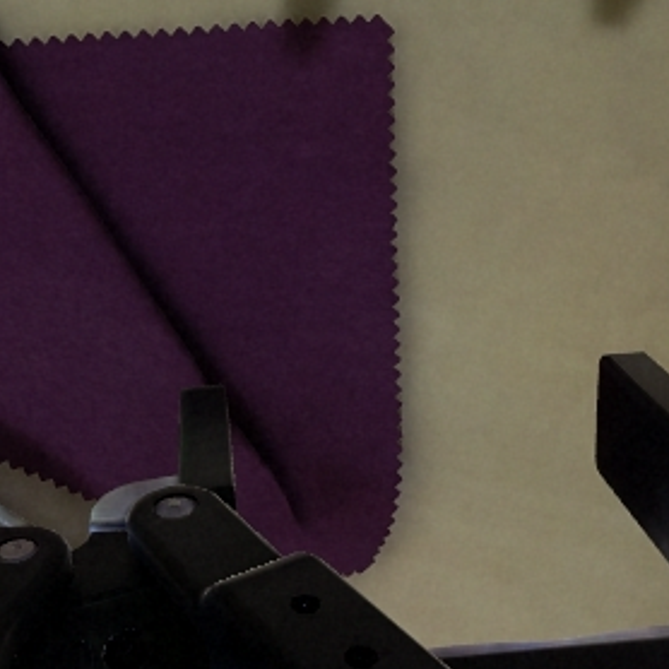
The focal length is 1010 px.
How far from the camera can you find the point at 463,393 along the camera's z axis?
0.269m

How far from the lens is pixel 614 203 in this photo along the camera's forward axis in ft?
0.839

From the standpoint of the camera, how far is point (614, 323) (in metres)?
0.267

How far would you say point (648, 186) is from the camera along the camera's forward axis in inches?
10.05

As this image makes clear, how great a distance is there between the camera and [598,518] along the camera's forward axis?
28.7 centimetres

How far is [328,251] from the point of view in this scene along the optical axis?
248mm

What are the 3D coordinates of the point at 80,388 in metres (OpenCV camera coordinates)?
(-0.064, 0.014, 0.251)

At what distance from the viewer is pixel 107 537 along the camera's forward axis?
0.125 meters

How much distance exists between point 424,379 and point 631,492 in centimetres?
10.8

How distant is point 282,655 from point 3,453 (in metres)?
0.185

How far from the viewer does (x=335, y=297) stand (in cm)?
25.2

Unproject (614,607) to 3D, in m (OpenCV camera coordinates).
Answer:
(0.078, 0.077, 0.298)

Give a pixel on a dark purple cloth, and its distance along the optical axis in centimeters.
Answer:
(239, 196), 24.1 centimeters

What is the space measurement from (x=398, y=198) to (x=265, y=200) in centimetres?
3.2
